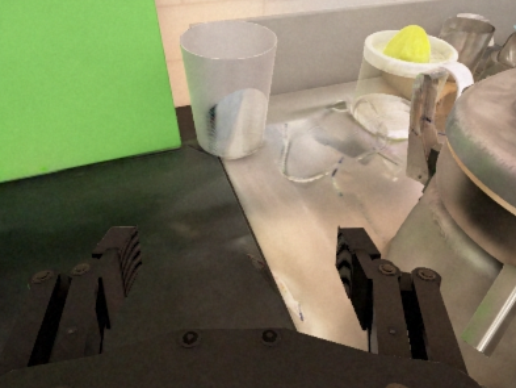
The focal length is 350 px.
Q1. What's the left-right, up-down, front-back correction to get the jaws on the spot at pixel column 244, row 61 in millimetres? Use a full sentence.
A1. The move is 0 millimeters right, 42 millimeters up and 380 millimeters forward.

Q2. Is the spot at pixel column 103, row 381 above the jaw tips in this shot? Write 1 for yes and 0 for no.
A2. 0.

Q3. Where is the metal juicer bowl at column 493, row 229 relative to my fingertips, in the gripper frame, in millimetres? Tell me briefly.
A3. You'd move 180 millimeters right, 59 millimeters down and 108 millimeters forward.

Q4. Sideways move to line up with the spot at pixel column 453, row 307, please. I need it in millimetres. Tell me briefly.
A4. From here, 184 millimeters right.

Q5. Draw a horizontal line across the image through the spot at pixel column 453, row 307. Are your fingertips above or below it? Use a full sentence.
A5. The fingertips appear above the spot at pixel column 453, row 307 in the image.

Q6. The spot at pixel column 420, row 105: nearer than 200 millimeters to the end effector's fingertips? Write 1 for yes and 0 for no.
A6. 0

